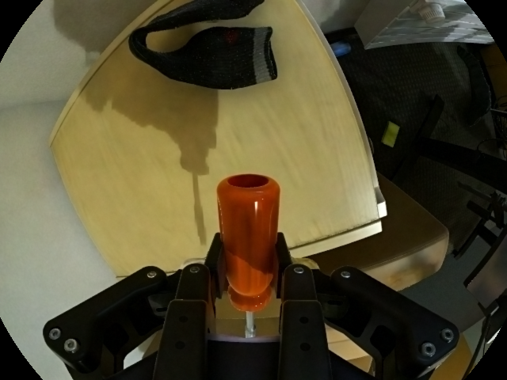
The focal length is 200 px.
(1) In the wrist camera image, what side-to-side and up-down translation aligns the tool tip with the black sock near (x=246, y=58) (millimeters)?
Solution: Left: 3mm; up: 138mm.
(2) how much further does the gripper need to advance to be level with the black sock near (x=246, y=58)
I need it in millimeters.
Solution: 54mm.
